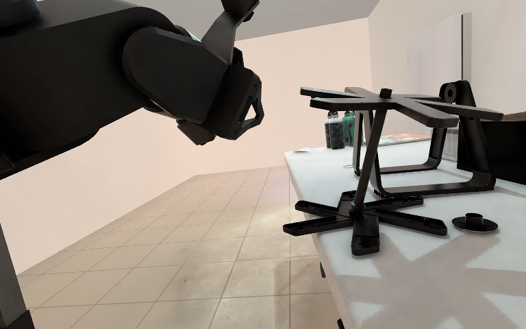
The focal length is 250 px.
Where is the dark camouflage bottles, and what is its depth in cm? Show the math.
Pixel: (334, 135)
Edges: (335, 115), (338, 149)
Size in the image = √((338 − 335)² + (149 − 115)²) = 34 px
Actual size ≈ 18.1 cm
Distance from the camera = focal length × actual size ÷ size in the image = 250 × 18.1 ÷ 34 = 133.1 cm
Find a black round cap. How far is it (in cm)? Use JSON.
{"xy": [479, 224], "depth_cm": 35.2}
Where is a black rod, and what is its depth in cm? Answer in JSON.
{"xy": [356, 208], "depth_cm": 43.5}
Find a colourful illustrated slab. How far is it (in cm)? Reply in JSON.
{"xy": [399, 139], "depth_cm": 130.6}
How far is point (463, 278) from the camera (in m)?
0.26
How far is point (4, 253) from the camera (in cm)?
48.8
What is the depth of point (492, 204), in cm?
42.7
